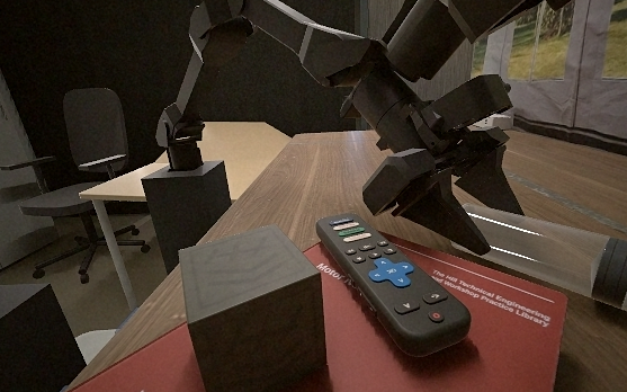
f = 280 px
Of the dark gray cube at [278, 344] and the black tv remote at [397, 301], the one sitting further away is the black tv remote.
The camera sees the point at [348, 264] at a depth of 17.9 centimetres.
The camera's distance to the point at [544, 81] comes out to 71.6 centimetres.
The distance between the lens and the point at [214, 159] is 167.1 centimetres.
